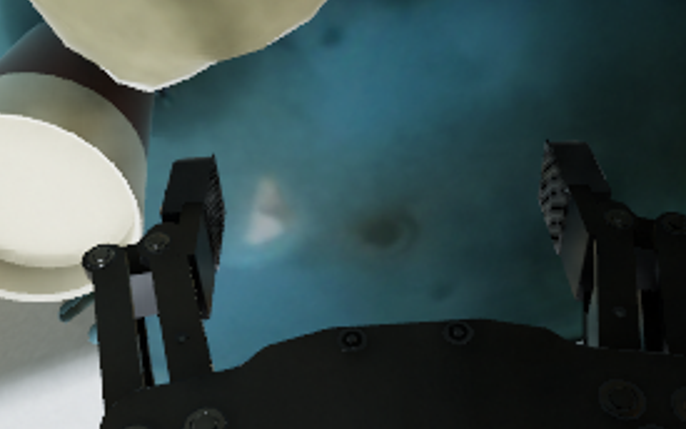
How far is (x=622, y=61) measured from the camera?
27.0cm

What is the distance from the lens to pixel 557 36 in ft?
0.86

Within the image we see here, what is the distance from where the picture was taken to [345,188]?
0.30 m

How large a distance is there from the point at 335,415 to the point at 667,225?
73 mm

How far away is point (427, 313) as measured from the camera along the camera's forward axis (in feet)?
1.12

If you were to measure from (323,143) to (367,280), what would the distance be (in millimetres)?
70

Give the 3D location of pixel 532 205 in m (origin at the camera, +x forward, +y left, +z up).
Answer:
(0.308, -0.074, 0.004)

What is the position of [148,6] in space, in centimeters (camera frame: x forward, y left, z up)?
(17.2, 4.3, 4.6)

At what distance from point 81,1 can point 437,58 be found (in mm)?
129

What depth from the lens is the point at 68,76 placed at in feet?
0.70

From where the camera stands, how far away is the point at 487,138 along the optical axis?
288 millimetres

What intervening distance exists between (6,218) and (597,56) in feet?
0.64

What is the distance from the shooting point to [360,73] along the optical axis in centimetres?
26.9

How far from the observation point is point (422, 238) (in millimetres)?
316

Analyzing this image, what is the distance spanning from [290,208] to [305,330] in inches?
2.62

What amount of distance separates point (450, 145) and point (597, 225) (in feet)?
0.47

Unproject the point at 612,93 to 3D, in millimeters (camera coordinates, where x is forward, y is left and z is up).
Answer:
(278, -96, 43)

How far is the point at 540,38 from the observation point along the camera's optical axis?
263mm
